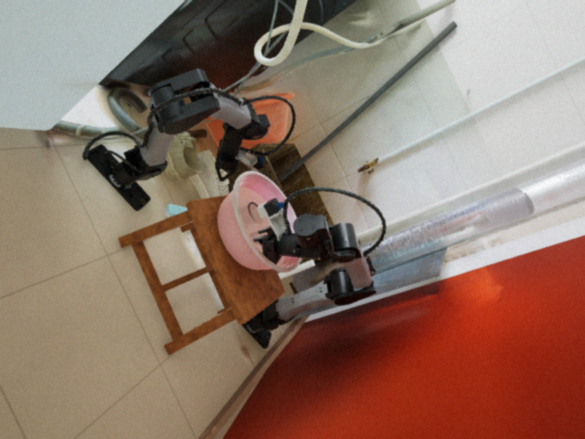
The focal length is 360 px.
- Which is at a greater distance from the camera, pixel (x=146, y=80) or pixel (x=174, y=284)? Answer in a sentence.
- My answer is pixel (x=146, y=80).
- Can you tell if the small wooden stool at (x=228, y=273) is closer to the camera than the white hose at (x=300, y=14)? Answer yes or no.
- no
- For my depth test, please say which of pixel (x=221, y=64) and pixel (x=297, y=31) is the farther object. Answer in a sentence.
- Pixel (x=221, y=64) is the farther one.
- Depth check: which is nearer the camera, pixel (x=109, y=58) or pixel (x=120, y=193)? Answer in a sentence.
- Pixel (x=109, y=58) is nearer the lens.
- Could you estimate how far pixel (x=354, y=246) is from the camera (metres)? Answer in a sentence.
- Pixel (x=354, y=246) sits about 0.807 m away.
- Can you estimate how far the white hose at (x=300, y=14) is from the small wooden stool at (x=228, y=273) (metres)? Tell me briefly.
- 0.564 m
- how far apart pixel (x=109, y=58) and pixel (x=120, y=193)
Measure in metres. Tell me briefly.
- Just about 0.386 m.
